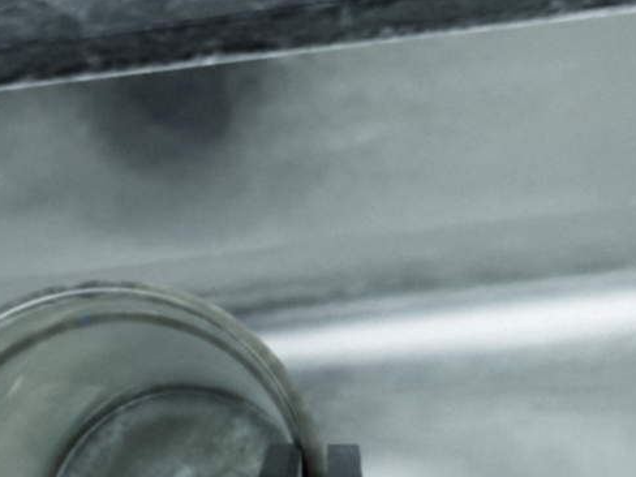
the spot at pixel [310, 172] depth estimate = 22.2 cm
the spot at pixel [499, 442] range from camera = 27.0 cm
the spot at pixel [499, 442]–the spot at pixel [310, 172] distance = 11.0 cm
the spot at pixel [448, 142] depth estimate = 21.4 cm
